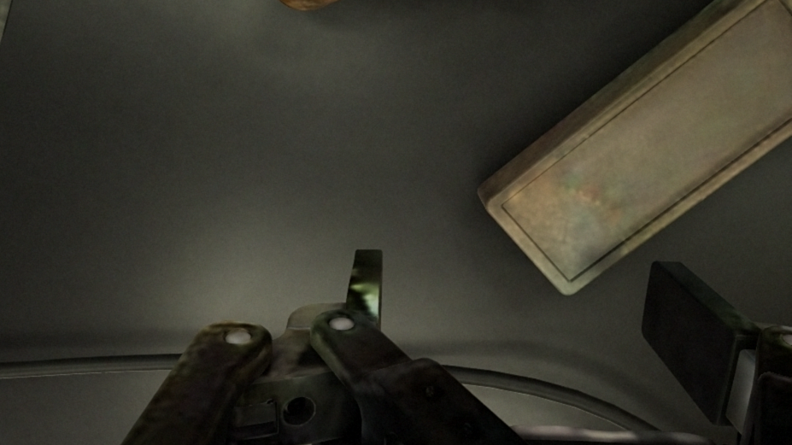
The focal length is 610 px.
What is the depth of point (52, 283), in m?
0.28
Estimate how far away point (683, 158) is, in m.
0.23
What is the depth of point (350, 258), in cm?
27.1
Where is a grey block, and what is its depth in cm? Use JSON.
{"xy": [648, 126], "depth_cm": 22.4}
